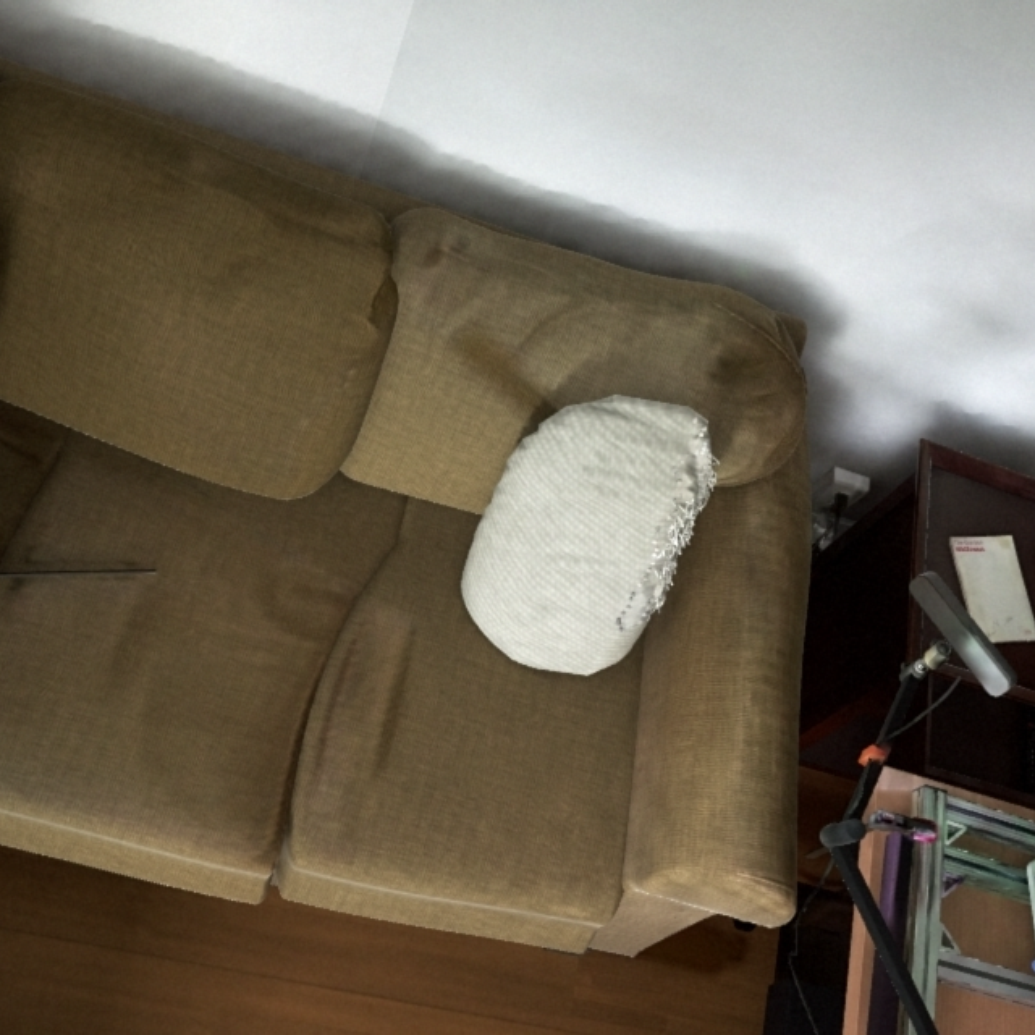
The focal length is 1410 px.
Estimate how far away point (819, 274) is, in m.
2.232
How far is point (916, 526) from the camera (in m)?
2.325
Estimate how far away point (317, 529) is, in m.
2.129
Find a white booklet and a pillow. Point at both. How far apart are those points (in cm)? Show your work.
White booklet: pixel (990, 579), depth ≈ 235.9 cm
Pillow: pixel (591, 594), depth ≈ 205.9 cm
Offset in the image plane ≈ 65.3 cm
Depth offset = 235.9 − 205.9 = 30.0 cm
Distance = √(offset in the image plane² + depth offset²) = √(65.3² + 30.0²) = 71.9 cm
